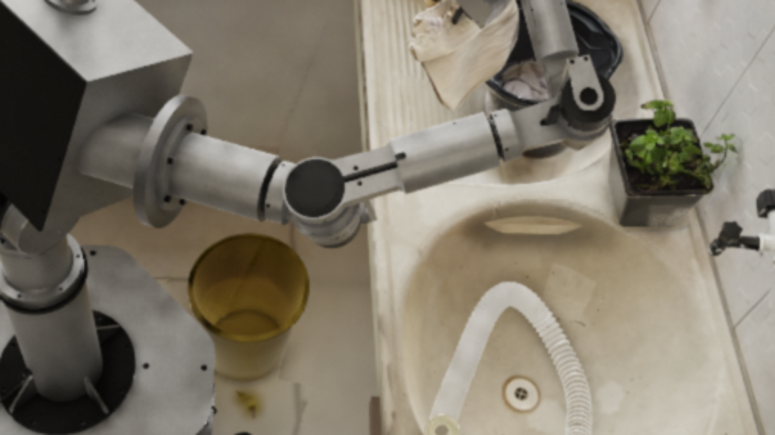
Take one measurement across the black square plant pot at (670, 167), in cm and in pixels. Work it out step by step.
Real size ≈ 18.5 cm
Opposite edges: (609, 163), (721, 163)
Size in the image = 721 − 609 = 112 px
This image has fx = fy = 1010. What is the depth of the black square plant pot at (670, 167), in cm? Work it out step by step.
Distance from the camera = focal length × real size / size in the image = 1010 × 18.5 / 112 = 166.8 cm
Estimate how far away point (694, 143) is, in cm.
163.2
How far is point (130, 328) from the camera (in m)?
1.98
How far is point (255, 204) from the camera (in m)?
1.19
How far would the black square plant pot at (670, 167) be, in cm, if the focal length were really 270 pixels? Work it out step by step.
Distance from the camera = focal length × real size / size in the image = 270 × 18.5 / 112 = 44.6 cm
